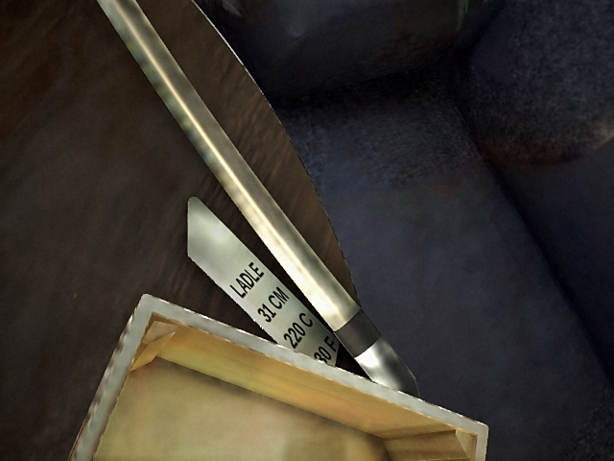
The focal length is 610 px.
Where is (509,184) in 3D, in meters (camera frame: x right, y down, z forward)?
(0.416, -0.093, 1.250)

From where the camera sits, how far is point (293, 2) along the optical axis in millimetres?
967

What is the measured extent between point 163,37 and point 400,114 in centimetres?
94.8

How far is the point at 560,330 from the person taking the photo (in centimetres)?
117.6

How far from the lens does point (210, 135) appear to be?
0.26 m

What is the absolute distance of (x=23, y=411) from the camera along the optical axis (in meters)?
0.22

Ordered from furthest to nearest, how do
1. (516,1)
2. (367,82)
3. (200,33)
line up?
(367,82) → (516,1) → (200,33)

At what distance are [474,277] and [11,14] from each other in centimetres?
97.9

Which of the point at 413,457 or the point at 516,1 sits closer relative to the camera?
the point at 413,457

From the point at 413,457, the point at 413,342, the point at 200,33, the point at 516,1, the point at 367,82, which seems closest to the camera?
the point at 413,457

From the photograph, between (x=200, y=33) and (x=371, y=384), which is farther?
(x=200, y=33)

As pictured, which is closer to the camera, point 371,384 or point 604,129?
point 371,384

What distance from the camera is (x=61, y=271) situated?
24.5 cm

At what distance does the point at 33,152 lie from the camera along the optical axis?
0.26 meters

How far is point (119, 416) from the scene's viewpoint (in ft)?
0.75

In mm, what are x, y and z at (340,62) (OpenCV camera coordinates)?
(58, -295, 1076)

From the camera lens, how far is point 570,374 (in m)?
1.15

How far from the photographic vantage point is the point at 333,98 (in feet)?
3.81

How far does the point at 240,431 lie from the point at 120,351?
0.263 ft

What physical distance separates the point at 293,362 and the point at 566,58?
3.424ft

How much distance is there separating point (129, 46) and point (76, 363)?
12.7 cm

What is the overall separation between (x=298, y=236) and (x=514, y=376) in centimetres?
94.2

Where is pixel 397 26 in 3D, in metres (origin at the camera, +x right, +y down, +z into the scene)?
(0.159, -0.357, 1.069)
